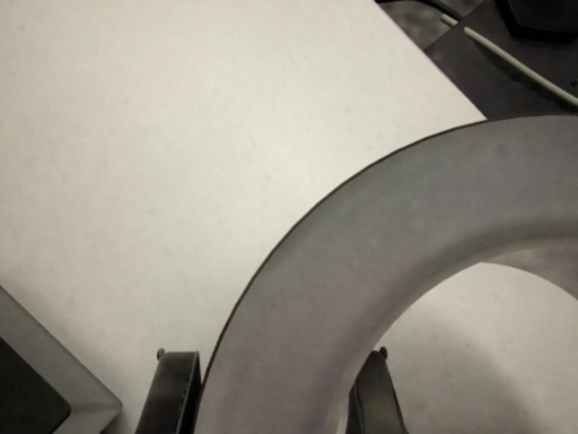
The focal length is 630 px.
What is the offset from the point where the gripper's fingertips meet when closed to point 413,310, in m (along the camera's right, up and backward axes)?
(0.045, 0.004, -0.091)

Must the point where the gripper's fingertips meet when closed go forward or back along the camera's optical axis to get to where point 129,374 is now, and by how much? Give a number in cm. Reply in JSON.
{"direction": "forward", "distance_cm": 7.5}

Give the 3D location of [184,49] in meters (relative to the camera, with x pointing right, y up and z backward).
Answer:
(-0.038, 0.061, -0.231)

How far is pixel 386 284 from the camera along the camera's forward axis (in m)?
0.098

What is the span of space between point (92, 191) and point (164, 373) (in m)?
0.116

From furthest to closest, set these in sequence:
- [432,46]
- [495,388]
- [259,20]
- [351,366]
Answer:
1. [432,46]
2. [259,20]
3. [495,388]
4. [351,366]

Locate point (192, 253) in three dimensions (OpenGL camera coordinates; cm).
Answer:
(-3.2, -1.2, -21.1)

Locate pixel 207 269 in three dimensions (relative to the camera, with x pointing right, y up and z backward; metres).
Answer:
(-0.027, -0.017, -0.210)

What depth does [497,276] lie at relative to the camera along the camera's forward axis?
222 mm

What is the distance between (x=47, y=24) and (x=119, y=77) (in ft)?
0.108

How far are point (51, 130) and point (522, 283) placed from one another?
0.171 meters

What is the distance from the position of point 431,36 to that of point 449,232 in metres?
1.248

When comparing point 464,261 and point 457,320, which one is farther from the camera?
point 457,320

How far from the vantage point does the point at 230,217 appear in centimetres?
21.6

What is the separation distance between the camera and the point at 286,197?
0.220m

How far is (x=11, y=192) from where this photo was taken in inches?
8.25

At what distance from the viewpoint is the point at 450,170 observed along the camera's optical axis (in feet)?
0.331

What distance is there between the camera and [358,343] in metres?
0.097

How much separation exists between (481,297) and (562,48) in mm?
258

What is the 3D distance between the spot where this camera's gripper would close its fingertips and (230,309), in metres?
0.086

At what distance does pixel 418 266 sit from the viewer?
3.89 inches

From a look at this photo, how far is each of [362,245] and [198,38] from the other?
15.8 centimetres

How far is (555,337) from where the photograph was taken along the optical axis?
0.218 m

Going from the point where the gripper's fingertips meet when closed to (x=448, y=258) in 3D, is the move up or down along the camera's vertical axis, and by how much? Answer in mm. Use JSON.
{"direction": "up", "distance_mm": 29}

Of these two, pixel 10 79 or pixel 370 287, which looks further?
pixel 10 79

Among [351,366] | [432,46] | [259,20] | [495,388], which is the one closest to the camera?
[351,366]

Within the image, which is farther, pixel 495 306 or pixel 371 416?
pixel 495 306
